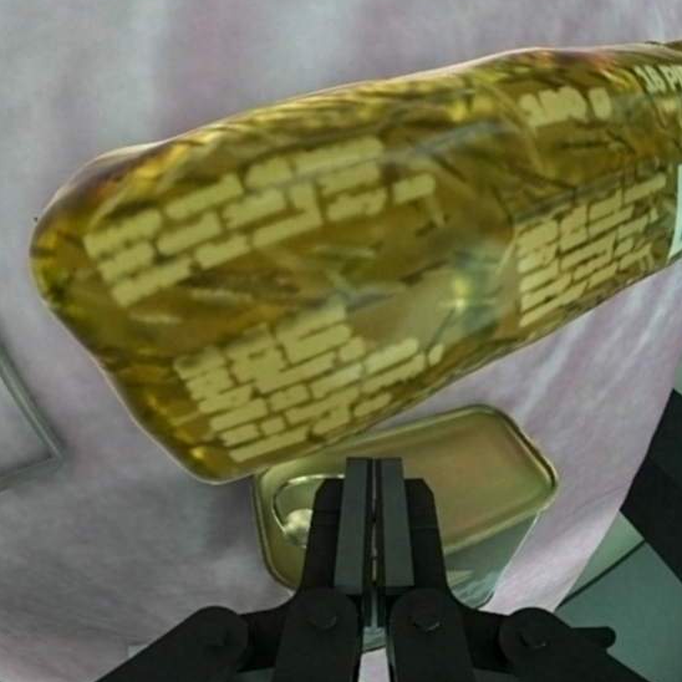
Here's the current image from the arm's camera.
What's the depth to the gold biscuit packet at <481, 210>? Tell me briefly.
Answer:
47 mm.
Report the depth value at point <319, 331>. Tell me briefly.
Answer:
About 49 mm.
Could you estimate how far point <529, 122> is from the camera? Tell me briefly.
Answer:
Maybe 43 mm.
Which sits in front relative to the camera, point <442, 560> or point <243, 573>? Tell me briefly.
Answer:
Point <442, 560>, I think.
